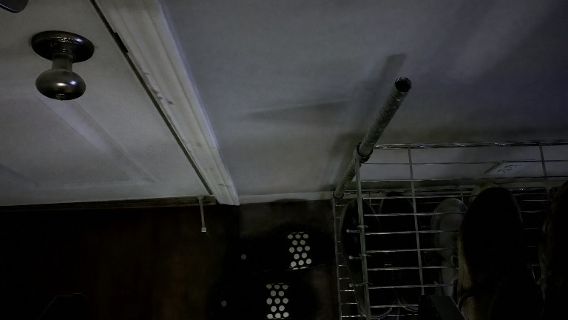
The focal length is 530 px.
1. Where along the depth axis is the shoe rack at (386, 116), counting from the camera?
0.734 m or so.
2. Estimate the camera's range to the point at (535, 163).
About 1.260 m.
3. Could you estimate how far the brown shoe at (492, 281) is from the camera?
It's roughly 0.806 m from the lens.
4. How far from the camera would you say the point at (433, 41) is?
I'd say 0.635 m.
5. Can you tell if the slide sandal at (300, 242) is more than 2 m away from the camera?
No.
